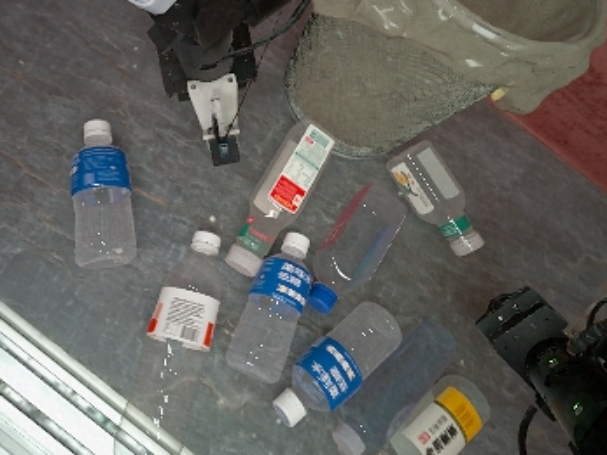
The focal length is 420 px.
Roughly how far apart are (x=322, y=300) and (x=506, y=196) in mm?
401

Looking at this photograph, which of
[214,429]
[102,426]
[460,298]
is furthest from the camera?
[460,298]

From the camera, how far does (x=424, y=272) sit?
0.620 m

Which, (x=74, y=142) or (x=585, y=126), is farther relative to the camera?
(x=585, y=126)

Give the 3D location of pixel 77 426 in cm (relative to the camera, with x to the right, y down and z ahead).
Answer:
(-21.9, 18.8, 40.2)

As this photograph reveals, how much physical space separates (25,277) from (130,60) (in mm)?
303

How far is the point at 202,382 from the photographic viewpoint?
460 mm

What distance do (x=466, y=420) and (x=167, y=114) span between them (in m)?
0.496

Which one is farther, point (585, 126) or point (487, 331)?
point (585, 126)

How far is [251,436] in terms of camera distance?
1.536ft

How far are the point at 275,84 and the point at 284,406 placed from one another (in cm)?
42.0

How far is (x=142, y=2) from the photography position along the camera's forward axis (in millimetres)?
229

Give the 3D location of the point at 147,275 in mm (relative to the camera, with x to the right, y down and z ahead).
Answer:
(-178, 52, 462)

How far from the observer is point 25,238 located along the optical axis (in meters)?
0.417

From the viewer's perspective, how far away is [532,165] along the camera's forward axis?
2.546 ft

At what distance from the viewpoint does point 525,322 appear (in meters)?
0.447

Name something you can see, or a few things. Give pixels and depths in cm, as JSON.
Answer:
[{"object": "clear plastic bottle", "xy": [417, 182], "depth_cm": 60.3}, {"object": "grey bin", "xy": [481, 90], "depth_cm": 45.1}]

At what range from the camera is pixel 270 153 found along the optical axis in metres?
0.571
